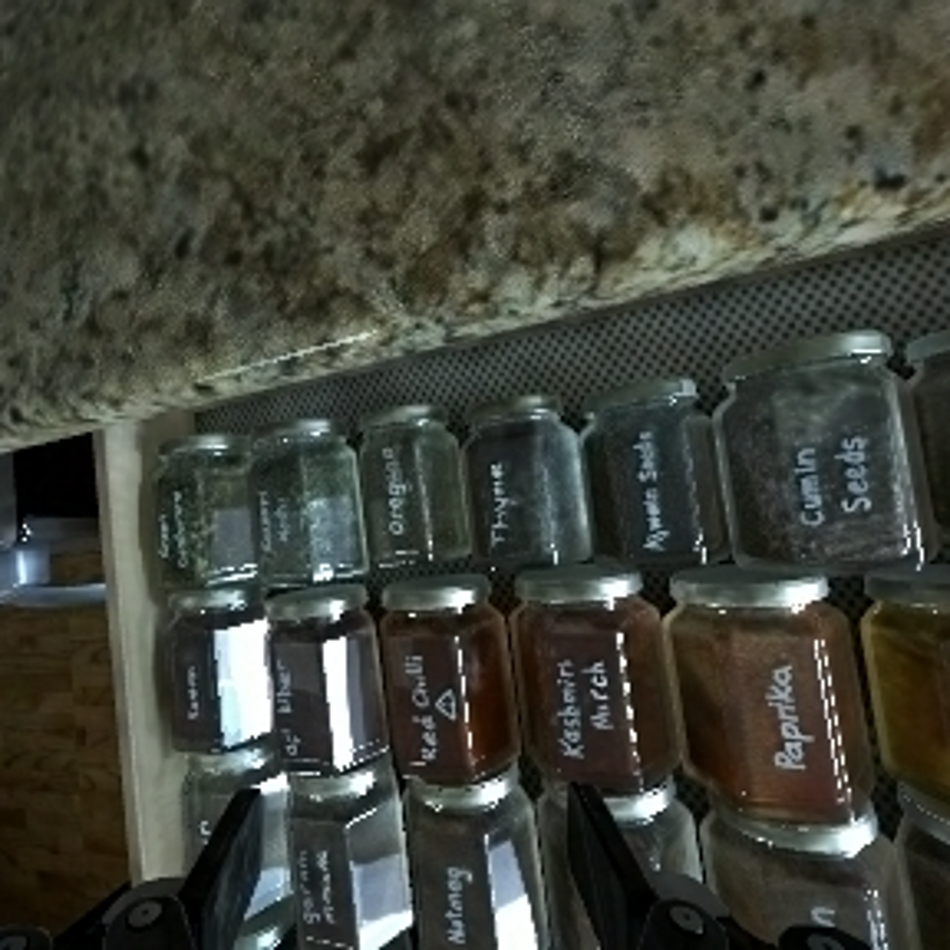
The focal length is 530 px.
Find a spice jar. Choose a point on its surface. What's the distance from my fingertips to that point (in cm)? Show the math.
Where the fingertips would meet: at (414, 802), depth ≈ 14.1 cm
Spice jar: at (536, 493), depth ≈ 26.8 cm
Ahead = object depth - fingertip depth = 26.8 - 14.1 = 12.7 cm
Right of the fingertips ≈ 6.2 cm
Down from the fingertips ≈ -7.8 cm
Distance = √(ahead² + right² + down²) = √(12.7² + 6.2² + (-7.8)²) = 16.1 cm
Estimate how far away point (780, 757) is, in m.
0.220
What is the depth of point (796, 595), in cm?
22.4
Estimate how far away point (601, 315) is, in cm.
31.2
